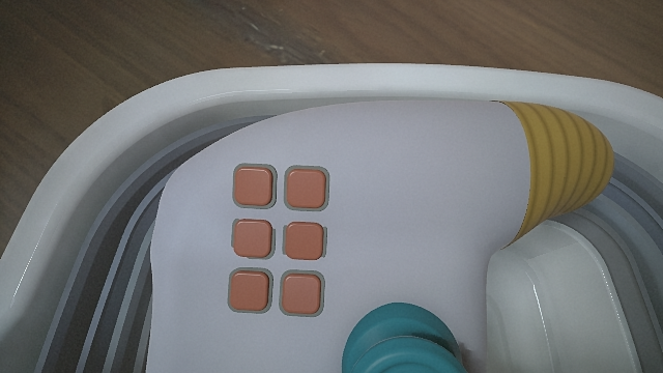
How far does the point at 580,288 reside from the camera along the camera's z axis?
0.117 m

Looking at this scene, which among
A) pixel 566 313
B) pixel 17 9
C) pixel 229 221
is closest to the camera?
pixel 229 221

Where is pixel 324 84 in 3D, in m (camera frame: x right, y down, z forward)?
(-0.002, -0.035, 0.112)

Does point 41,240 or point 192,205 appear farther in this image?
point 41,240

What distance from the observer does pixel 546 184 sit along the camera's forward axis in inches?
2.59

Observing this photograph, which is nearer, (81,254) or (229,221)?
(229,221)

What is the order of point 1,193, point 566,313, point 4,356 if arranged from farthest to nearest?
point 1,193 → point 566,313 → point 4,356

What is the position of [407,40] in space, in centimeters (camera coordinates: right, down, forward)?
(4.1, -7.9, 17.9)

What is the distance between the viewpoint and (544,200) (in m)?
0.066

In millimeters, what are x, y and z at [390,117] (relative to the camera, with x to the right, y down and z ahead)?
(11, -13, 62)

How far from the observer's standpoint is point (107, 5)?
184mm

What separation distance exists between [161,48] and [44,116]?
0.065m

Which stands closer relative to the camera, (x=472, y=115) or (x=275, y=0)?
(x=472, y=115)

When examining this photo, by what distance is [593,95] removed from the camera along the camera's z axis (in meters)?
0.111

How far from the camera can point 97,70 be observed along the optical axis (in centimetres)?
17.0

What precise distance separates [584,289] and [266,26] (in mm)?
188

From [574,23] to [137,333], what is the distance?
25.2cm

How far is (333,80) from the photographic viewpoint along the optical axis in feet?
0.369

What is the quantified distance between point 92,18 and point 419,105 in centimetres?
20.3

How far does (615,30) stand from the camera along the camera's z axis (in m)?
0.183

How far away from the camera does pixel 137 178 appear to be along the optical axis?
0.351ft

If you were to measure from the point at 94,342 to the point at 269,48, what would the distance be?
148mm

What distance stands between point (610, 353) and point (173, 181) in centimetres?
14.0
